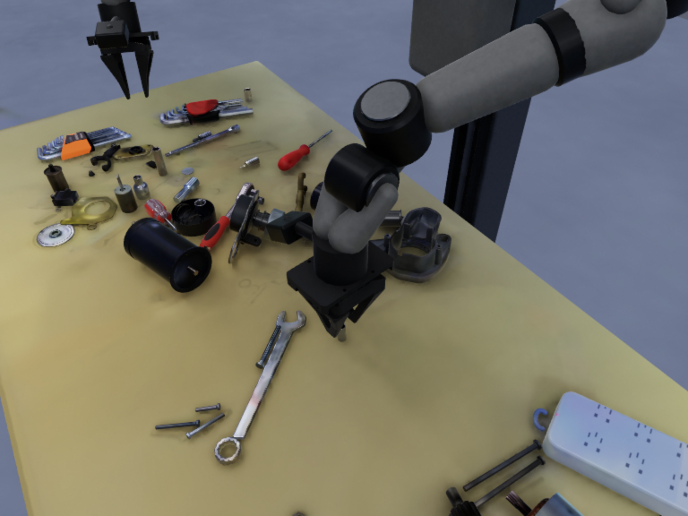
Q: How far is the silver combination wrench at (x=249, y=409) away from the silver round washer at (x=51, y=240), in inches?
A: Roughly 17 inches in a straight line.
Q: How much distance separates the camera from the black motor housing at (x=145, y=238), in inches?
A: Approximately 28 inches.
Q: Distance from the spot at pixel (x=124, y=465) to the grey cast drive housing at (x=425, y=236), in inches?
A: Looks like 19 inches.
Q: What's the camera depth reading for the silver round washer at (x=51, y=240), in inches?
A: I'd say 31 inches.
